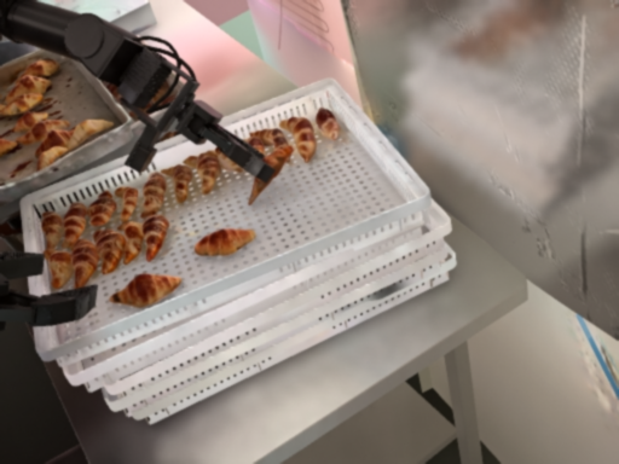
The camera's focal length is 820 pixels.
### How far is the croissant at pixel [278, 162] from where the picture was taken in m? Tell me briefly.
The camera is 1.33 meters from the croissant at pixel [278, 162].

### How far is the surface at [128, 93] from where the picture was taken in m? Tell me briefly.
The camera is 1.32 meters from the surface at [128, 93].

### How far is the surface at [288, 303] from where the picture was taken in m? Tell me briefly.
The camera is 1.27 meters from the surface at [288, 303].

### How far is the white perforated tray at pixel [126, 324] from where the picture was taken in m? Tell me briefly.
The camera is 1.17 meters from the white perforated tray at pixel [126, 324].

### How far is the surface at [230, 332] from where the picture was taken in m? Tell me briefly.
The camera is 1.25 meters from the surface at [230, 332].

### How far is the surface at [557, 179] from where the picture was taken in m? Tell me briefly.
The camera is 1.17 meters from the surface at [557, 179].

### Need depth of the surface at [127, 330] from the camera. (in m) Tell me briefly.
I'd say 1.20 meters.

